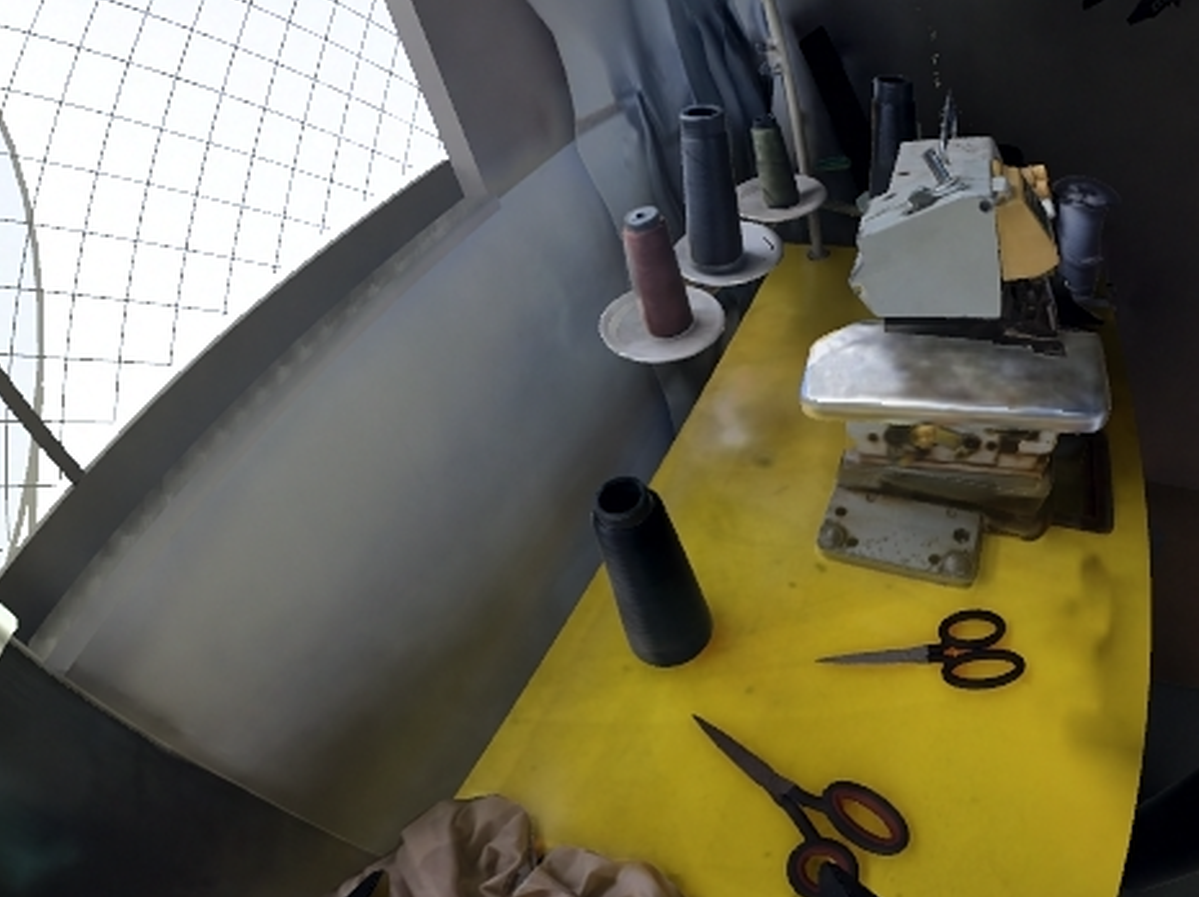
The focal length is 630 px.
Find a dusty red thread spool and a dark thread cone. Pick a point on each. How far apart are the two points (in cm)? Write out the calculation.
Dusty red thread spool: pixel (640, 248), depth ≈ 53.8 cm
Dark thread cone: pixel (648, 604), depth ≈ 42.8 cm
Offset across the image ≈ 28.2 cm
Depth offset = 53.8 − 42.8 = 11.0 cm
Distance = √(offset across the image² + depth offset²) = √(28.2² + 11.0²) = 30.3 cm
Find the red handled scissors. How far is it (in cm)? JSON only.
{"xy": [877, 805], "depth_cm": 33.8}
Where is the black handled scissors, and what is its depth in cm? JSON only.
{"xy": [952, 679], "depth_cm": 38.5}
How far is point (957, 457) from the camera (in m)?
0.438
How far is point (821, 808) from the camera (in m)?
0.352
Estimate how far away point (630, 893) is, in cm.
33.6
